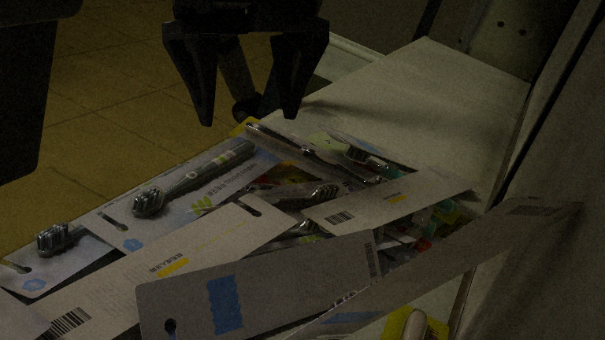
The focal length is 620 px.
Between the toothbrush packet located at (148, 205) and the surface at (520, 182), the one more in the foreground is the toothbrush packet located at (148, 205).
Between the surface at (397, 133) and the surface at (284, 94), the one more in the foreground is the surface at (284, 94).
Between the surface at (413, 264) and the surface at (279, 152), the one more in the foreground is the surface at (413, 264).
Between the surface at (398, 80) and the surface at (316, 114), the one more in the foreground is the surface at (316, 114).
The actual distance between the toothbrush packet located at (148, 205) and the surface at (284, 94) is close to 15cm.
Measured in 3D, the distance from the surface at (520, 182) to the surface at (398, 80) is 56cm.
